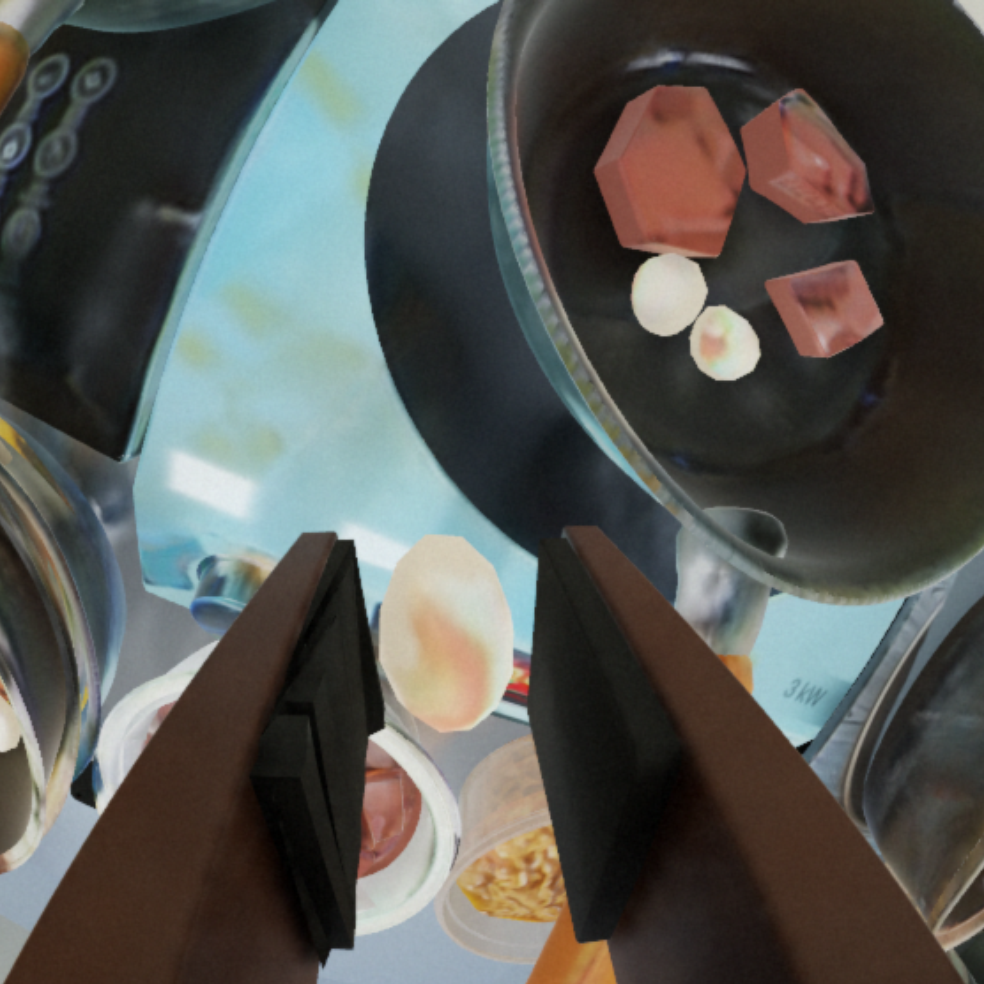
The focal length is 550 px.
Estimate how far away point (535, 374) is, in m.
0.161
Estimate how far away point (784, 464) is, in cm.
16.5
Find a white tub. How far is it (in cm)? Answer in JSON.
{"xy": [425, 862], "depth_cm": 23.4}
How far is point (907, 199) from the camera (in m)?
0.116
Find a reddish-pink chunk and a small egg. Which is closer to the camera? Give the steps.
Reddish-pink chunk: pixel (806, 172), depth ~ 11.1 cm
Small egg: pixel (425, 597), depth ~ 6.8 cm
Comparison: 6.8 < 11.1
Answer: small egg
